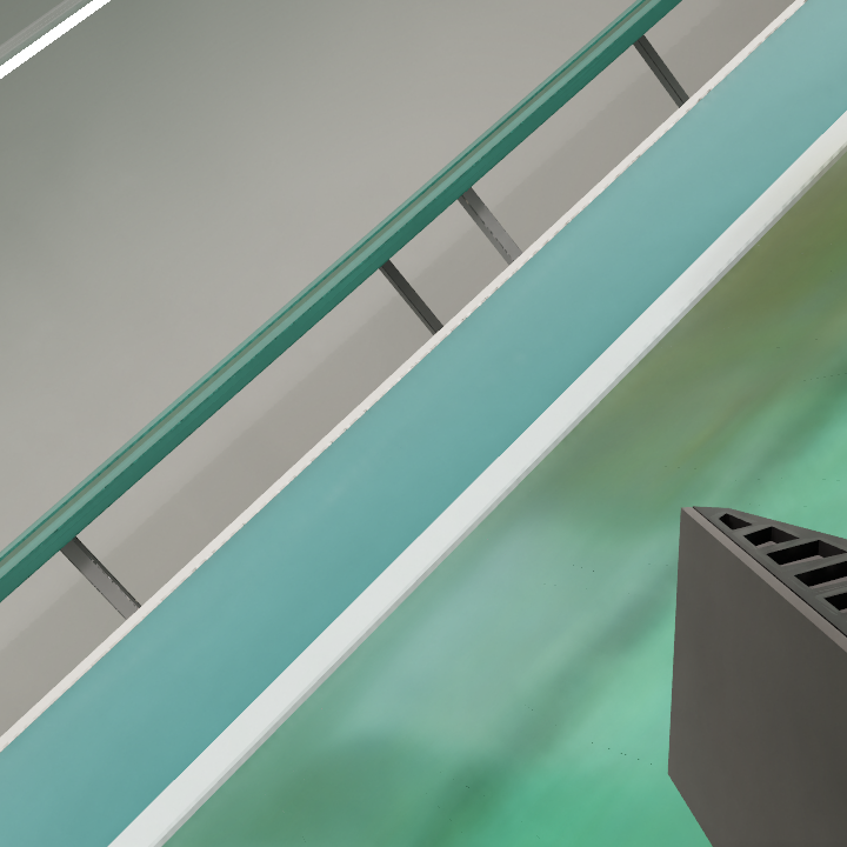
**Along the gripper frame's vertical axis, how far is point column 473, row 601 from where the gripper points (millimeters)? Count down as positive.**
+91

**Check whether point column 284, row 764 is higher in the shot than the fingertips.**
no

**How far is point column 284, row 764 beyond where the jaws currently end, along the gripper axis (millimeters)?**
255

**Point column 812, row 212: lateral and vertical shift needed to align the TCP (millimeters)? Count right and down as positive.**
(+207, -56)

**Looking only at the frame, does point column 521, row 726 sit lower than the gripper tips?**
yes

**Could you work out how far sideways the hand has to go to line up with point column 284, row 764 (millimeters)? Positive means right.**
-30

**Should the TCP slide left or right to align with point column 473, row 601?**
right

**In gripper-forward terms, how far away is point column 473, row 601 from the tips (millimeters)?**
266

